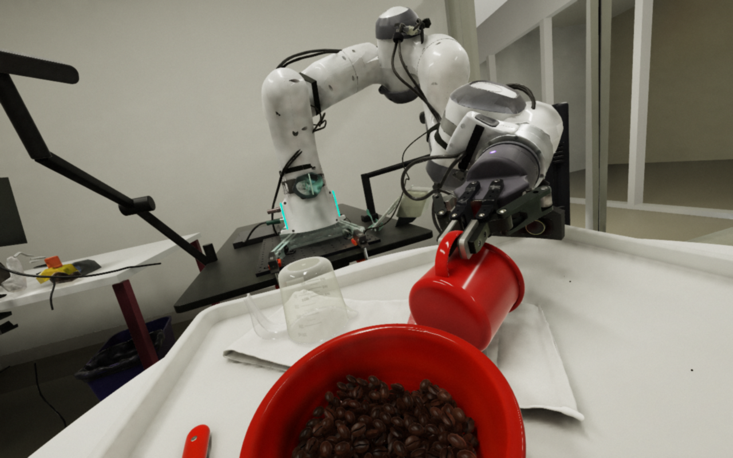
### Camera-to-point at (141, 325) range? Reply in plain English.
The distance between the lens and the point at (141, 325) is 41.2 in.

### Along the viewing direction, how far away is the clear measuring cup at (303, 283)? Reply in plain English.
The range from the camera to the clear measuring cup at (303, 283) is 12.1 in.

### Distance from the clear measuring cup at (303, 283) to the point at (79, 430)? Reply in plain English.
Straight-line distance, the point at (79, 430) to the clear measuring cup at (303, 283): 10.4 in.

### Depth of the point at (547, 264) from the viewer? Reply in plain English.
Measured from the camera, the point at (547, 264) is 16.3 in away.

